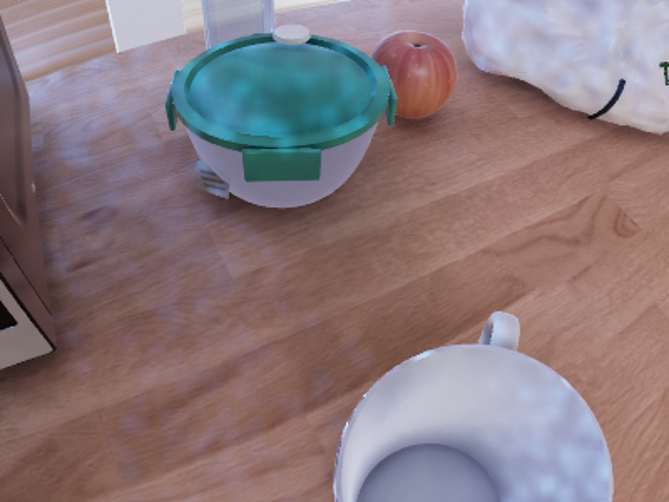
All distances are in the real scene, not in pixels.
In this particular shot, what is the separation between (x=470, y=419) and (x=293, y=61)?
9.71 inches

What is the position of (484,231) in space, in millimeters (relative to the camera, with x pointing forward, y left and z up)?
(344, -106, 13)

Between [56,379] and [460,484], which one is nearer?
[460,484]

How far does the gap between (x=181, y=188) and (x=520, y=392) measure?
0.269 metres

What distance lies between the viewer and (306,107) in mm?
289

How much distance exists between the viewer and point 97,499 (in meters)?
0.211

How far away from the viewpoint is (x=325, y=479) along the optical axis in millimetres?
232

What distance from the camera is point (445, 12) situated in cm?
58.3

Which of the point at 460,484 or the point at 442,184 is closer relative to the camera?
the point at 460,484

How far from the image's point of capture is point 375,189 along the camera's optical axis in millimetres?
363

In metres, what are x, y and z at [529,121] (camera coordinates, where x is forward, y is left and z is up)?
(0.436, -0.185, 0.119)

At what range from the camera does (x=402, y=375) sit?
0.184m

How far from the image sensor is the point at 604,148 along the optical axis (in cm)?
42.2

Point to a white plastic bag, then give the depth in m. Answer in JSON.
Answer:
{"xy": [589, 47], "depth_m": 0.382}

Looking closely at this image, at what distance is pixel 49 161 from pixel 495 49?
0.406 m

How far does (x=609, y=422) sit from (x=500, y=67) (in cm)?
32.2

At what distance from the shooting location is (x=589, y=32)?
377mm
